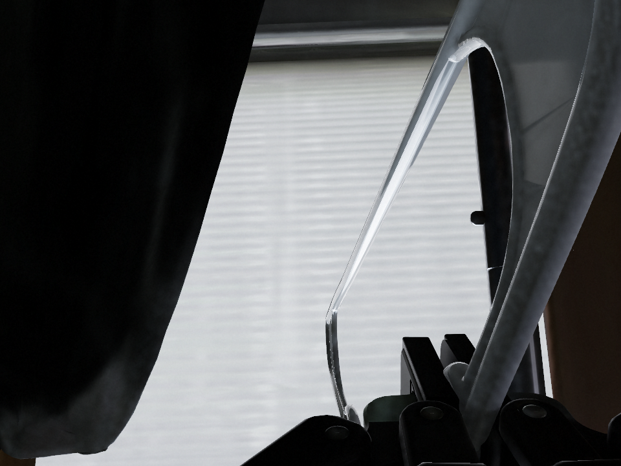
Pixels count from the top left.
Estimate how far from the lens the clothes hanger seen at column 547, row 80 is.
3.5 in
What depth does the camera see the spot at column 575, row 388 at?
43.3 in
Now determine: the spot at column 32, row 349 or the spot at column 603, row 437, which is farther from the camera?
The spot at column 32, row 349
